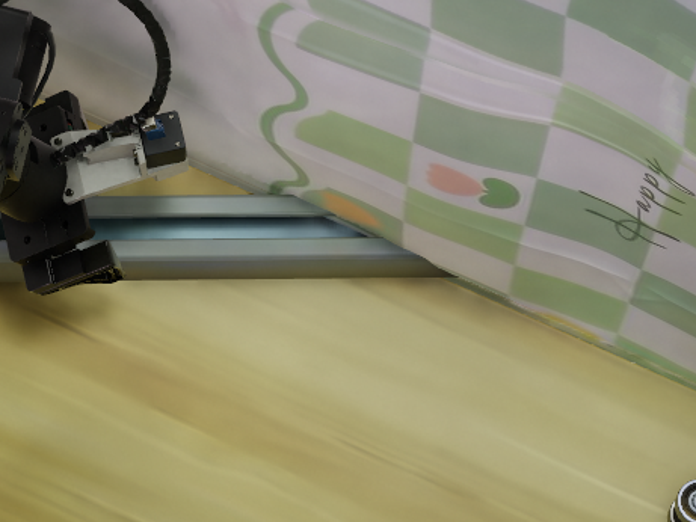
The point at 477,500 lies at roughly 2.17 m from the camera.
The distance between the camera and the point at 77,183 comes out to 2.04 m.
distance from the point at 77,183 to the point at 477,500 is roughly 0.39 m
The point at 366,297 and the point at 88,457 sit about 0.25 m from each other.
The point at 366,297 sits 2.23 m from the camera.
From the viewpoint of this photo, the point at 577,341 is 2.22 m away.
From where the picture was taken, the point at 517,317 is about 2.23 m away.
